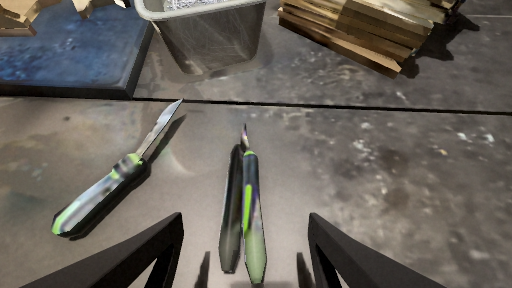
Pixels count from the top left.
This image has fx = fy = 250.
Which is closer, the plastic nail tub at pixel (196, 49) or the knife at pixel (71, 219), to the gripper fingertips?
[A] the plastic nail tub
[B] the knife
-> [B] the knife
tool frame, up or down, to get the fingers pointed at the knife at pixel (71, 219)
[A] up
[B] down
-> [B] down
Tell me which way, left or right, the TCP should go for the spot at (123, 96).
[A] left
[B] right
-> [A] left
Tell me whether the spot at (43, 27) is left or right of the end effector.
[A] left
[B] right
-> [A] left
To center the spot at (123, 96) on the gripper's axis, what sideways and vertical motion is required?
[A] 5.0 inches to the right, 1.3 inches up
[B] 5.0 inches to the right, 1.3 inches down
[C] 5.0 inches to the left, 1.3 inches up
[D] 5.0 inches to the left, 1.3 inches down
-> [C] 5.0 inches to the left, 1.3 inches up
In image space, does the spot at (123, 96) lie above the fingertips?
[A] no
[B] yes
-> [B] yes
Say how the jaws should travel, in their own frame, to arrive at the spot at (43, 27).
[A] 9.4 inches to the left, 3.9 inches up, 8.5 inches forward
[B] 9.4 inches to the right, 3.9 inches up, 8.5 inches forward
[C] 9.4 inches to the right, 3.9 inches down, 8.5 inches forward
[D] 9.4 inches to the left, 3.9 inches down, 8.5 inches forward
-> [A] 9.4 inches to the left, 3.9 inches up, 8.5 inches forward
